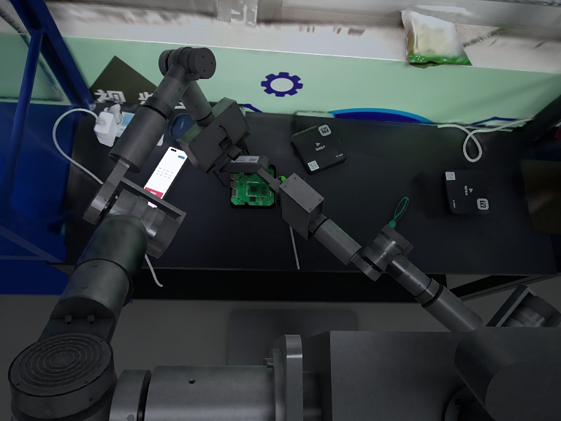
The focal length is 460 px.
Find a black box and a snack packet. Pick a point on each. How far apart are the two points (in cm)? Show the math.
Black box: pixel (469, 191), depth ~ 114.8 cm
Snack packet: pixel (429, 40), depth ~ 98.0 cm
Offset in the image plane ~ 34.6 cm
Depth offset = 114.8 - 98.0 = 16.8 cm
Straight-line distance = sqrt(offset in the image plane**2 + depth offset**2) = sqrt(34.6**2 + 16.8**2) = 38.5 cm
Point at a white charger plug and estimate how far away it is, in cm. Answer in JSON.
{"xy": [108, 125], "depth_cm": 102.5}
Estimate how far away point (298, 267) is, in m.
1.072
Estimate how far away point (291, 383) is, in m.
0.434
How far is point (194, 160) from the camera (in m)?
1.016
